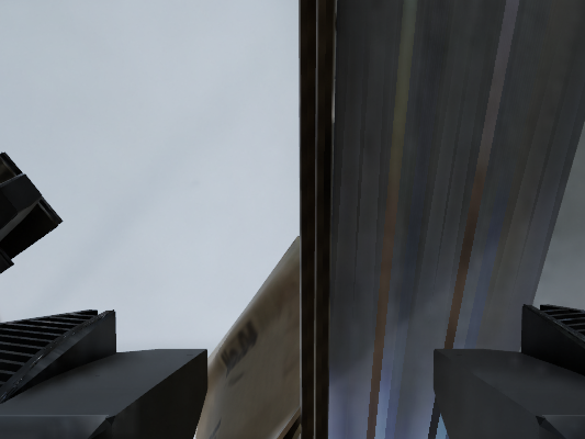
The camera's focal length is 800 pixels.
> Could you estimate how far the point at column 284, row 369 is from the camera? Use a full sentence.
From where the picture was taken, the point at column 284, row 369 is about 54.4 cm away.
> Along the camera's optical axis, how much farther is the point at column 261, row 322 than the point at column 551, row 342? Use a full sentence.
Relative to the point at column 551, row 342, the point at column 261, row 322 is further back by 49.6 cm.
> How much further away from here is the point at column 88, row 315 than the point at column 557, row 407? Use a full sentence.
The depth offset of the point at column 88, row 315 relative to the point at column 557, row 407 is 4.8 cm.
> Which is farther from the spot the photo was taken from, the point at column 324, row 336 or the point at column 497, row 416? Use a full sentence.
Out of the point at column 324, row 336 and the point at column 497, row 416, the one further from the camera is the point at column 324, row 336.
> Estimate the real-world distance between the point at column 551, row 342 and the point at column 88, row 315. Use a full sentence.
The distance of the point at column 551, row 342 from the point at column 88, row 315 is about 7.1 cm.
